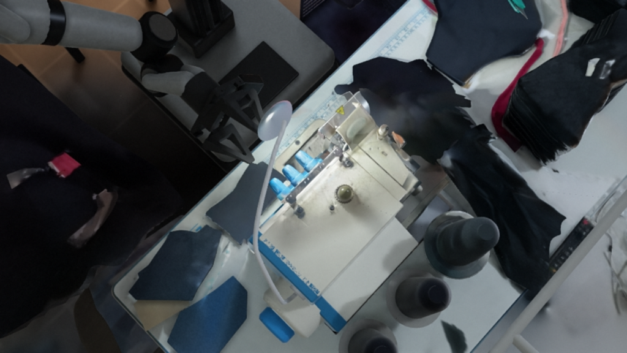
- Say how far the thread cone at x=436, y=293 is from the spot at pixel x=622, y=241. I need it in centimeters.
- 46.2 cm
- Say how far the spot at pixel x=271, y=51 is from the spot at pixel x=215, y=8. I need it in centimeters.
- 21.6 cm
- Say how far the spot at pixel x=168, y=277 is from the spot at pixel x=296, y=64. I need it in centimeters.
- 91.0 cm
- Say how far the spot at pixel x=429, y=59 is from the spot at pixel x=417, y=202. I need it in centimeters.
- 31.6 cm
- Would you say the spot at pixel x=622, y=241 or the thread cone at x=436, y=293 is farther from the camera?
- The spot at pixel x=622, y=241
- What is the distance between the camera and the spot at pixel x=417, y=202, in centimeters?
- 100.4 cm
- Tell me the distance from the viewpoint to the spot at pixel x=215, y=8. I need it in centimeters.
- 164.2 cm
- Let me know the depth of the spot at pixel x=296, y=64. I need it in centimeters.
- 178.0 cm
